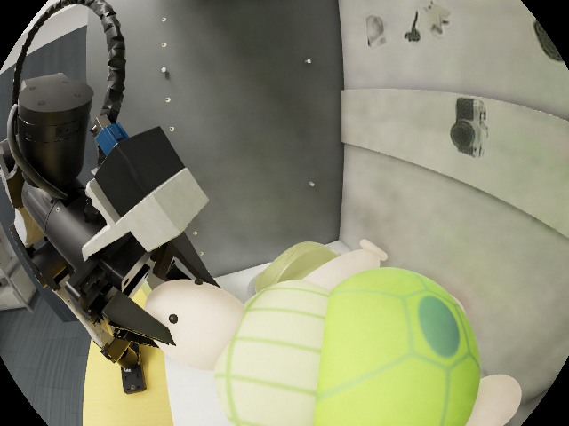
What distance is the point at (467, 230) from the camera at? (Unit: inches) Number only.
5.8
What distance is the point at (148, 382) from the camera at? (Unit: inches) Number only.
14.6
What distance is the point at (387, 114) from the camera at? (Unit: inches) Number only.
7.8
What distance is the point at (186, 389) from the camera at? (Unit: inches) Number only.
5.8
